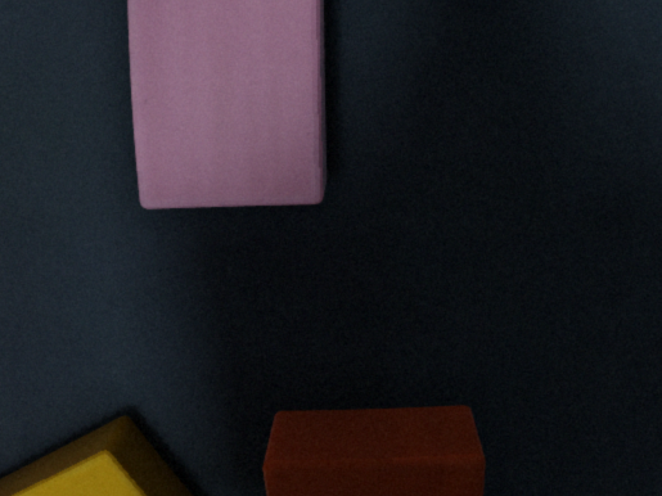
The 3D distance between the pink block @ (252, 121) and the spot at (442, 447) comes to 5.5 cm.
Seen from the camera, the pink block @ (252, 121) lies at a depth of 9.9 cm.
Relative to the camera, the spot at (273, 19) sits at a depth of 9.4 cm.
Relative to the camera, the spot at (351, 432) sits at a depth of 9.0 cm.
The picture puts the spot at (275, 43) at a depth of 9.5 cm.
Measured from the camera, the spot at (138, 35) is 9.5 cm away.
